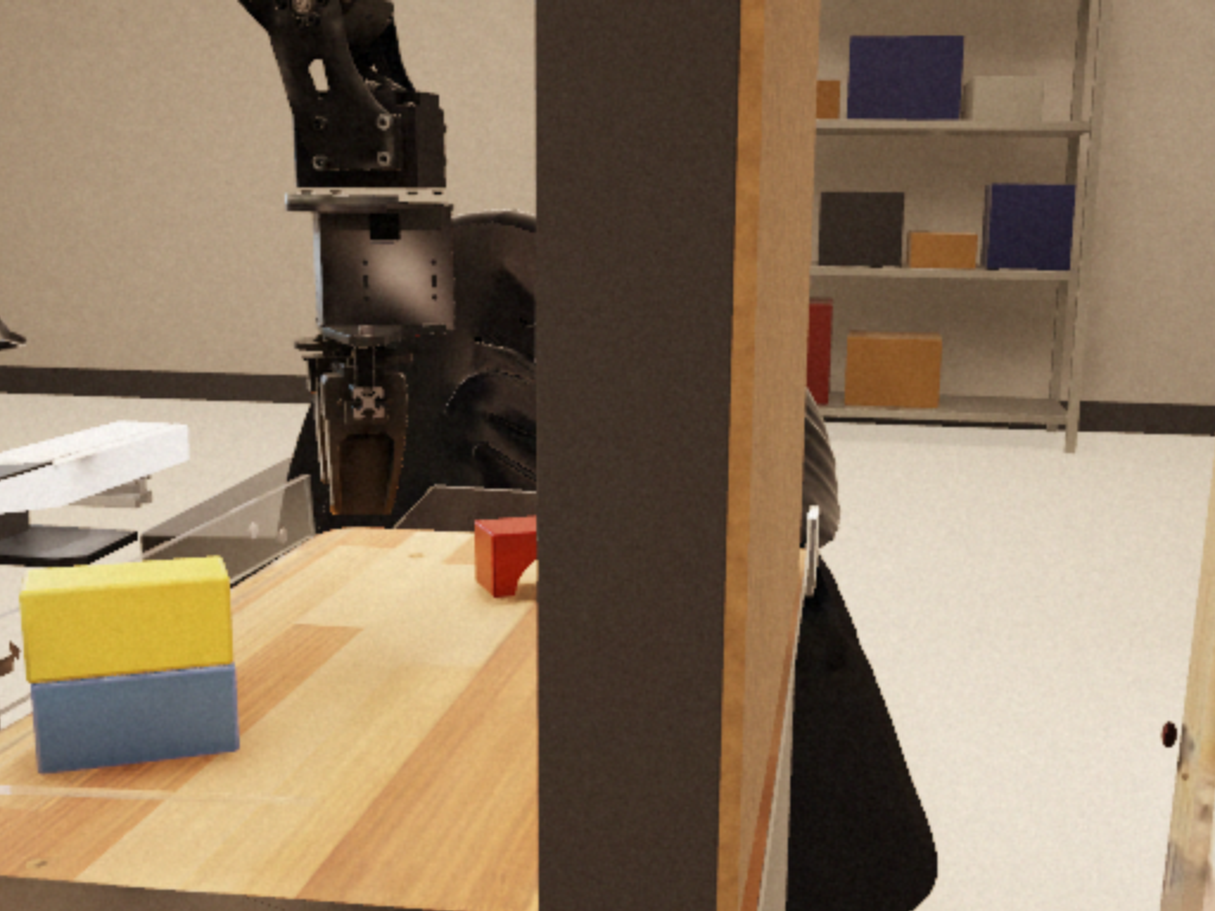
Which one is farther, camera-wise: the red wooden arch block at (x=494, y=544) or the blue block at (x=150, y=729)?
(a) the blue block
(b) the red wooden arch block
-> (b)
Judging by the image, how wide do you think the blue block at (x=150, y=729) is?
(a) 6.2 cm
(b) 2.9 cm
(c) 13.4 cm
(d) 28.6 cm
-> (b)
